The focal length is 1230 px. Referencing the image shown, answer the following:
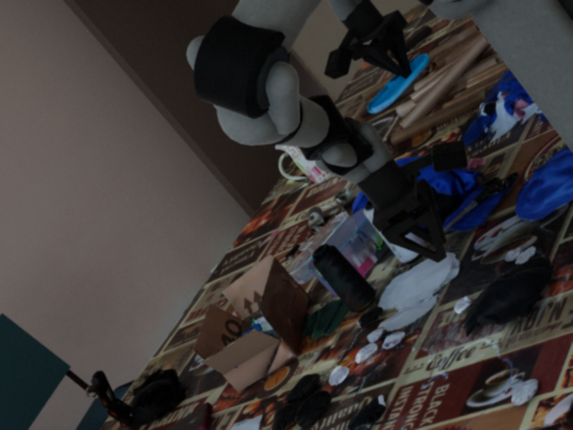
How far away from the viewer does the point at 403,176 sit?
154.1 cm

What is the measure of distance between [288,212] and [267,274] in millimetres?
503

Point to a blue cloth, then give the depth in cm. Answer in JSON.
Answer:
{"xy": [553, 190], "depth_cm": 164.9}

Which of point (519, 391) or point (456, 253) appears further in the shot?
point (456, 253)

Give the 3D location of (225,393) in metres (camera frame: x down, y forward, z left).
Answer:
(0.276, 1.898, 0.095)

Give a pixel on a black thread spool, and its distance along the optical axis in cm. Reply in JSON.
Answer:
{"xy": [360, 300], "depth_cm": 177.3}

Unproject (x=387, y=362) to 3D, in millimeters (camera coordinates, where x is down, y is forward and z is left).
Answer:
(192, 1598, -131)

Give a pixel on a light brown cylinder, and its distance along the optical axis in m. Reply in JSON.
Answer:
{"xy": [445, 87], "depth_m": 2.288}

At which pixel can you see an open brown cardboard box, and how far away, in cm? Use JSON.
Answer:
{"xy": [276, 300], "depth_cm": 185.2}

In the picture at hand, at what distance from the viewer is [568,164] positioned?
165.8 cm

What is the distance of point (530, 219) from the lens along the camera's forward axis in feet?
5.384

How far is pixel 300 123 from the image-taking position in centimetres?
130.8

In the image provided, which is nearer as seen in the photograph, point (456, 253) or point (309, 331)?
point (456, 253)

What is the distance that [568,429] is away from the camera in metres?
1.224

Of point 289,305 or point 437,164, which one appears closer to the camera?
point 437,164

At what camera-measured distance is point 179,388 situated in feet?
6.681

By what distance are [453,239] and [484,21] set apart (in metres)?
0.447

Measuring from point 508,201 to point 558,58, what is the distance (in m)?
0.380

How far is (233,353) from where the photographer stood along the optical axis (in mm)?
1802

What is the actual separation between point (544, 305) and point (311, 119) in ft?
1.171

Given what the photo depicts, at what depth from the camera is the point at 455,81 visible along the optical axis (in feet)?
7.506

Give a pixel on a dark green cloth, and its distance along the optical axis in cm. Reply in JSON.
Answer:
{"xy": [316, 322], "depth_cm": 187.0}
